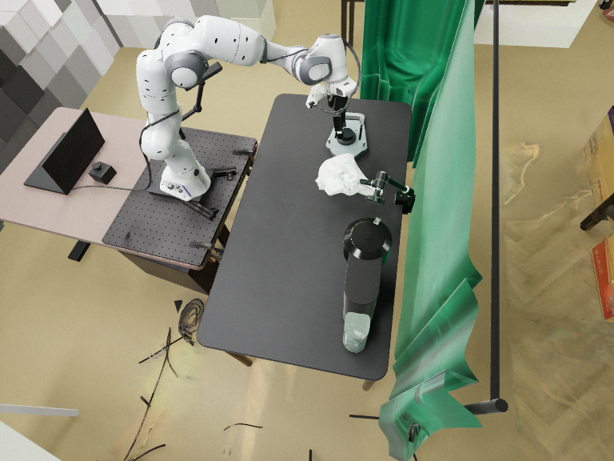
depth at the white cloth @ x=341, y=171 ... 1.35 m.
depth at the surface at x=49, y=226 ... 1.63 m.
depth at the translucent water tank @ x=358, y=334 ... 1.06 m.
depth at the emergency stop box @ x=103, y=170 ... 1.68 m.
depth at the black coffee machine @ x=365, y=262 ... 1.10 m.
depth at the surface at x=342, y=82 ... 1.23 m.
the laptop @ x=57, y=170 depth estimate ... 1.59 m.
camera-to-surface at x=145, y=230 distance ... 1.56 m.
